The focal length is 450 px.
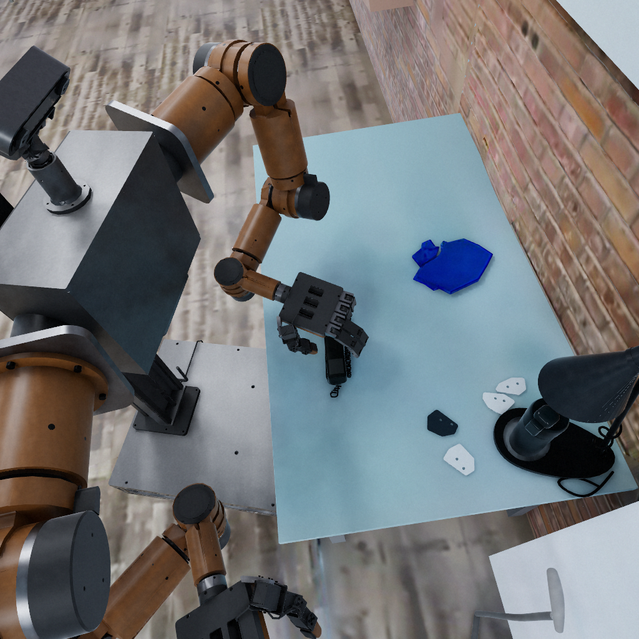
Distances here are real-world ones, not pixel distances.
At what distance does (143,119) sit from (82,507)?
26.06 inches

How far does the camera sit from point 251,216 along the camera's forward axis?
115.8 centimetres

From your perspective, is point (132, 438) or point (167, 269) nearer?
point (167, 269)

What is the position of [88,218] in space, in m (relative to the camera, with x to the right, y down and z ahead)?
(-0.341, -0.150, 0.658)

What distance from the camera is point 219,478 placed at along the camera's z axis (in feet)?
4.56

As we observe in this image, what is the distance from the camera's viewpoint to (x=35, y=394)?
1.869ft

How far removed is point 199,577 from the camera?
0.69m

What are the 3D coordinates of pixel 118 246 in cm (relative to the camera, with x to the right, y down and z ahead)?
(-31.3, -11.3, 69.2)

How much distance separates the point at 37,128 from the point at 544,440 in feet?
3.32

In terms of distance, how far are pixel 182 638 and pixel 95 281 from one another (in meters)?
0.54

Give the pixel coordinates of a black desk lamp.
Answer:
[608, 378]

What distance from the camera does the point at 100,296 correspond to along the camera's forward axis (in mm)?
661

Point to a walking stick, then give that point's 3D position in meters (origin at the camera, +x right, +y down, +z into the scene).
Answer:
(557, 595), at (0.496, 0.573, 0.927)

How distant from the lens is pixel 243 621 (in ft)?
2.09

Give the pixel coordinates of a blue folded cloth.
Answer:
[450, 272]

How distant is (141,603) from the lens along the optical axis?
2.335 ft

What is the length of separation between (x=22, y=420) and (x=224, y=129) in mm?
683

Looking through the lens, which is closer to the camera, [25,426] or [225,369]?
[25,426]

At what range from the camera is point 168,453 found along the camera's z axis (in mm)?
1447

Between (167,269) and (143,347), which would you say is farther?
(167,269)
